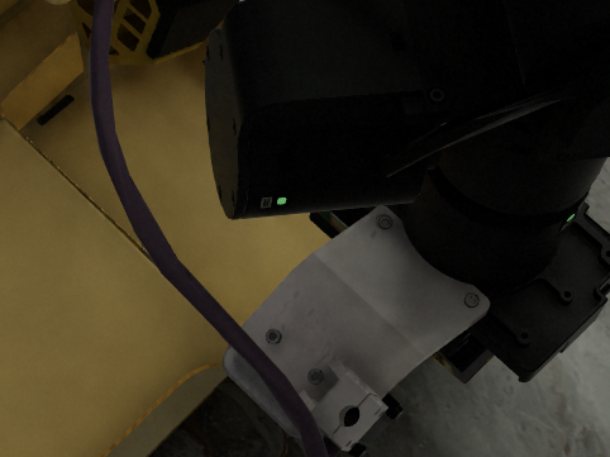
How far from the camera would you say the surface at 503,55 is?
539 mm
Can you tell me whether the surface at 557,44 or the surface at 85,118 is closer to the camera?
the surface at 557,44
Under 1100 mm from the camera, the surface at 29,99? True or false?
true
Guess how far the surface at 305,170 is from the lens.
547 mm
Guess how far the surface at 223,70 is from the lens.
551 mm
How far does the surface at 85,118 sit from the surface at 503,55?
298 mm
